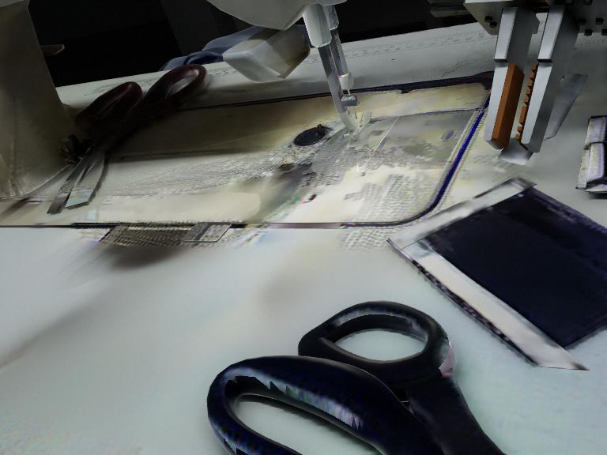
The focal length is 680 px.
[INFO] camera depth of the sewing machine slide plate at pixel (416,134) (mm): 419
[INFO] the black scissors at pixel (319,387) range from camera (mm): 242
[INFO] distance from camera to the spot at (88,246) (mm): 431
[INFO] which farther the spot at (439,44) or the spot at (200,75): spot at (200,75)
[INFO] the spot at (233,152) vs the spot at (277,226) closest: spot at (277,226)
